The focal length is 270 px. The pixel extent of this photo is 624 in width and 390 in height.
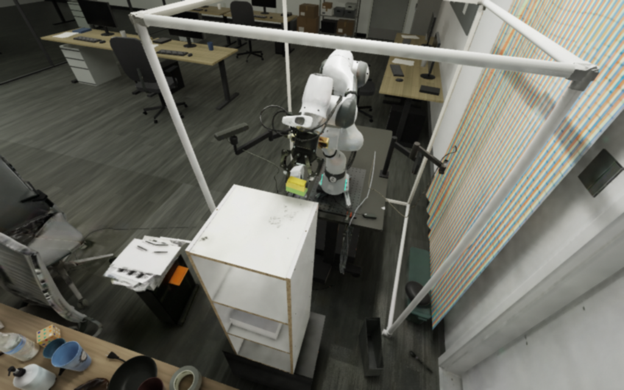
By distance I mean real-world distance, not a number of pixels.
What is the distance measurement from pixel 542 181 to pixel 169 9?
1.564m

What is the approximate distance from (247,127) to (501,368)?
178.0 cm

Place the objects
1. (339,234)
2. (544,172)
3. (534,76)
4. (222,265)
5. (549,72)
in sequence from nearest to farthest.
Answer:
(549,72), (222,265), (544,172), (534,76), (339,234)

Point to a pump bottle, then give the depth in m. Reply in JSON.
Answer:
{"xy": [30, 374], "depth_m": 0.999}

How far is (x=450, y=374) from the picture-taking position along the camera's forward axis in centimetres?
178.4

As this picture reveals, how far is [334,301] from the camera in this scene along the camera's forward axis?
2.122 meters

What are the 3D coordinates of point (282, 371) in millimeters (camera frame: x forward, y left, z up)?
(1381, 150, -893)

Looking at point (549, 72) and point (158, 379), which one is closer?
point (549, 72)

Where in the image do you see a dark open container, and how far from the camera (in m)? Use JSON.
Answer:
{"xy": [375, 342], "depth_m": 1.840}

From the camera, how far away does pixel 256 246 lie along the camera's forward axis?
0.785 metres

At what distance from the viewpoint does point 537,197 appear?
106.3 cm

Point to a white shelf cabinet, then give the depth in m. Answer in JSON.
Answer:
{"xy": [234, 269], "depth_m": 1.060}

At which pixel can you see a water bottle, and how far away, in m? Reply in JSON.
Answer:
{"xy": [16, 343], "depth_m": 1.078}

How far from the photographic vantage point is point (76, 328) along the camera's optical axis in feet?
4.710

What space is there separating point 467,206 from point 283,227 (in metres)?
1.400

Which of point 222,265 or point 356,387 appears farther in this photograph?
point 356,387

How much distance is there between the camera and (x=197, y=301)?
81.81 inches

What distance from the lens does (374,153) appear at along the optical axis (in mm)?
2034

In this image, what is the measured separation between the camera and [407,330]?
6.503 feet

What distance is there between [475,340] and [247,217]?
143.7 centimetres

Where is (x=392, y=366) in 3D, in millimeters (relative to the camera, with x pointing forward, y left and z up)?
(1810, -532, -1138)
